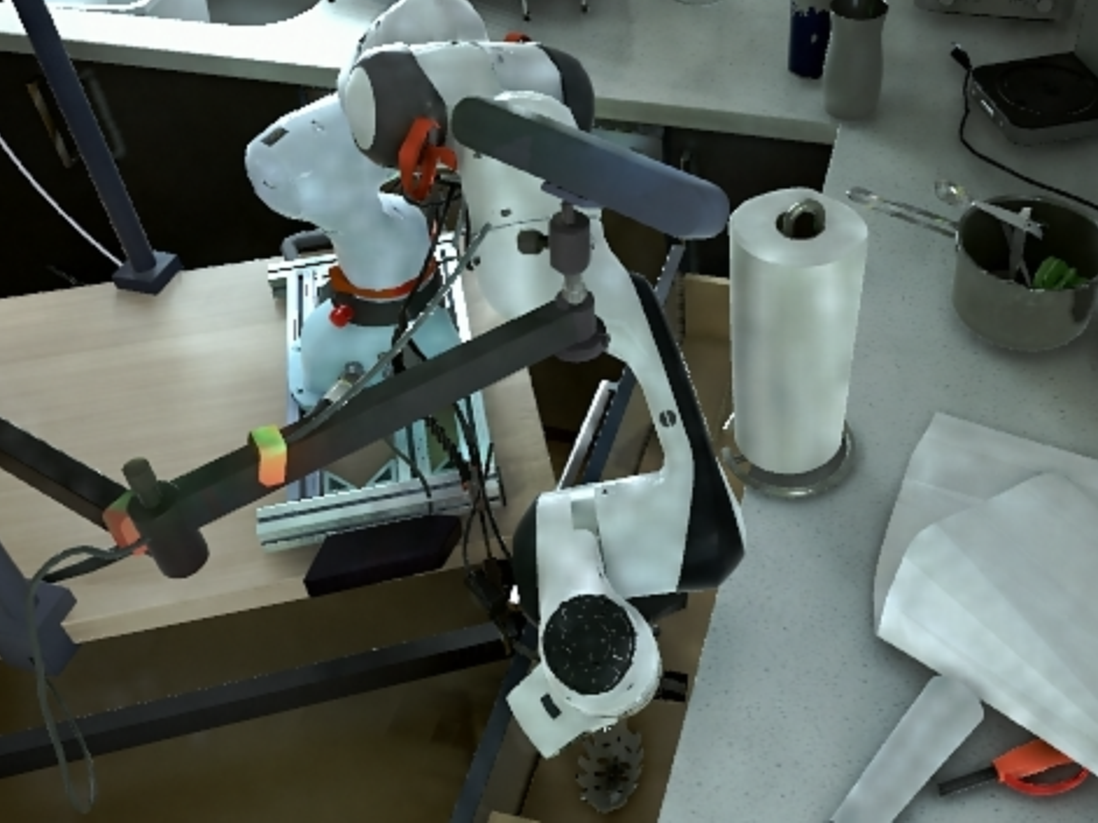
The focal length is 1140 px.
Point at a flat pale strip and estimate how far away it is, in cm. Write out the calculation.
Location: (880, 789)
Edge pixels: (884, 743), (930, 777)
Size in the image = √((930 − 884)² + (777 − 743)²) = 57 px
Real size ≈ 4.3 cm
Distance from the camera = focal length × real size / size in the image = 1140 × 4.3 / 57 = 86.0 cm
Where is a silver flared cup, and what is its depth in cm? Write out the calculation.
Location: (854, 89)
Edge pixels: (825, 54), (883, 58)
Size in the image = √((883 − 825)² + (58 − 54)²) = 58 px
Real size ≈ 8.0 cm
Distance from the camera = focal length × real size / size in the image = 1140 × 8.0 / 58 = 157.2 cm
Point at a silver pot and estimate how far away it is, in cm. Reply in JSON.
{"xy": [1029, 311], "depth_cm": 123.4}
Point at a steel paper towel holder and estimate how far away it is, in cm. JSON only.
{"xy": [810, 490], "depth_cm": 114.3}
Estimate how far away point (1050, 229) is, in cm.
134.2
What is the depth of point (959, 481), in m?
1.15
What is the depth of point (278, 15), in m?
2.34
